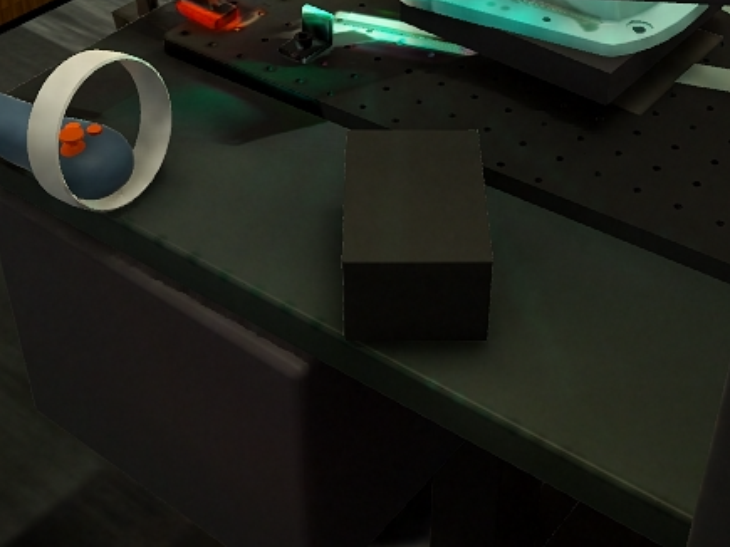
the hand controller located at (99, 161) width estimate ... 0.10 metres
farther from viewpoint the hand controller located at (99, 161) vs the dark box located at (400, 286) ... the hand controller
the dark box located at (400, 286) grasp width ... 0.07 metres
